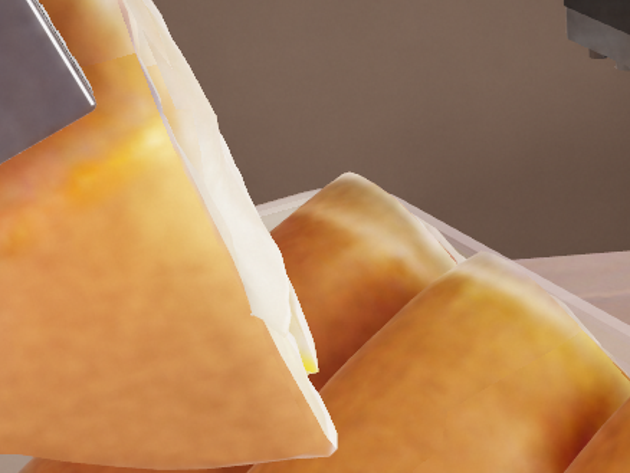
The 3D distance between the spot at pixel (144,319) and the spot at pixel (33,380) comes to 0.017 metres.
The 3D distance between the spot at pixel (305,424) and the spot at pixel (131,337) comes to 0.028 metres.
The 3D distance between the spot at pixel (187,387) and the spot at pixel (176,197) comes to 0.030 metres.
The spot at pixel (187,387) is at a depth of 0.412 metres.
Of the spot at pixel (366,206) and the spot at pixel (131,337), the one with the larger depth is the spot at pixel (366,206).
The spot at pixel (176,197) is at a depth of 0.394 metres.
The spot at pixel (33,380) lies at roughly 0.408 metres from the camera.
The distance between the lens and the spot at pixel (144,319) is 0.404 metres.
